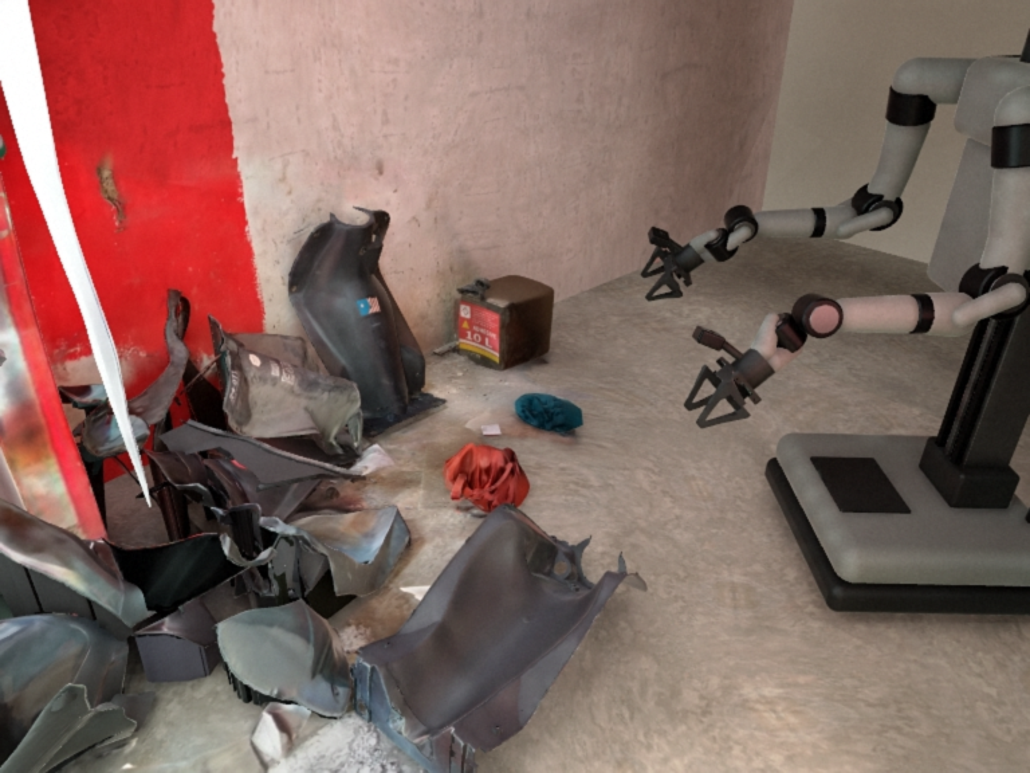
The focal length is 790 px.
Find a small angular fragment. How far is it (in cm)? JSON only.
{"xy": [282, 719], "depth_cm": 135.4}
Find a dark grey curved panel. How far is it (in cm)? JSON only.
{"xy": [330, 307], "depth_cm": 217.4}
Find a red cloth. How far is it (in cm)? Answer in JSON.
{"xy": [490, 489], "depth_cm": 191.3}
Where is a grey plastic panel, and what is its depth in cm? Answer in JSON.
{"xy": [301, 403], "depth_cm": 195.5}
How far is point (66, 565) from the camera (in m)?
1.342
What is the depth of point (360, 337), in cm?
219.3
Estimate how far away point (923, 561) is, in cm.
154.7
